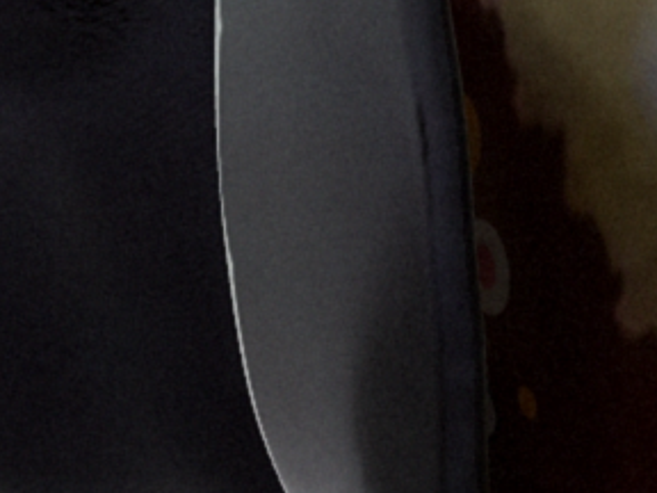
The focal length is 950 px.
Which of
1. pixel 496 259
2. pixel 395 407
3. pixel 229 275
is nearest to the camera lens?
pixel 395 407

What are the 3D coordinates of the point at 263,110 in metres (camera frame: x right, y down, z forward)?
(-0.008, -0.017, 0.122)

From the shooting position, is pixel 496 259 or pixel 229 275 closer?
pixel 229 275

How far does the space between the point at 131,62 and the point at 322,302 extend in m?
0.080

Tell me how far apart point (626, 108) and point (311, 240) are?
0.062m

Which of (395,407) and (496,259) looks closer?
(395,407)

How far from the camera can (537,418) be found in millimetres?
174

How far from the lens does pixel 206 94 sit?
0.152m

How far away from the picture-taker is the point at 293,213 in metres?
0.110

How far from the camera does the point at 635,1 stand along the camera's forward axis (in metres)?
0.136

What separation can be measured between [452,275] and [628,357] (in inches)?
3.50

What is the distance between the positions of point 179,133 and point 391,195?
0.273 feet

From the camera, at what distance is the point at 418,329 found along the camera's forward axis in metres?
0.073

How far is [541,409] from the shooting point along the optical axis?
0.172 metres

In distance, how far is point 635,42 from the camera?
0.137 metres

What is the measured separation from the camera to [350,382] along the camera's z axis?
94 millimetres

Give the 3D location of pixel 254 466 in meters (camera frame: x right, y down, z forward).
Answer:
(-0.012, 0.037, 0.158)

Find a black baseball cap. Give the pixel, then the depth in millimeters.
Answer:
(211, 195), 149 millimeters
